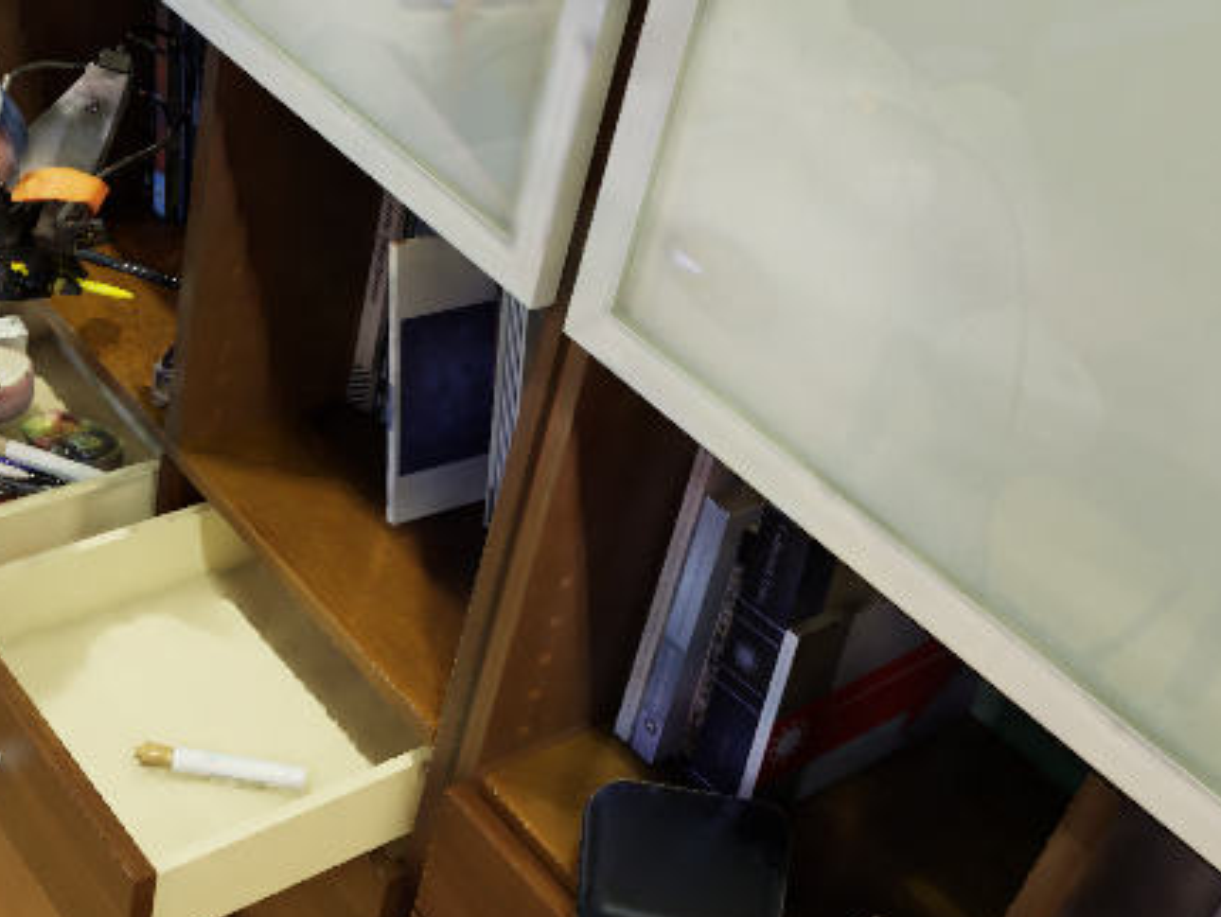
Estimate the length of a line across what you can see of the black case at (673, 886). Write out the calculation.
Real size ≈ 12.1 cm
Edge pixels: (579, 871), (783, 905)
Size in the image = √((783 - 579)² + (905 - 871)²) = 207 px
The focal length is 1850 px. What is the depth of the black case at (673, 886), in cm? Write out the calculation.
Distance from the camera = focal length × real size / size in the image = 1850 × 12.1 / 207 = 108.1 cm
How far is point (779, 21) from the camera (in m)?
0.806
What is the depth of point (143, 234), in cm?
163.7
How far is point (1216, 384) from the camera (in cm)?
68.4
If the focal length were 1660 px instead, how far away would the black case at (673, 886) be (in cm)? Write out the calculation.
Distance from the camera = focal length × real size / size in the image = 1660 × 12.1 / 207 = 97.0 cm
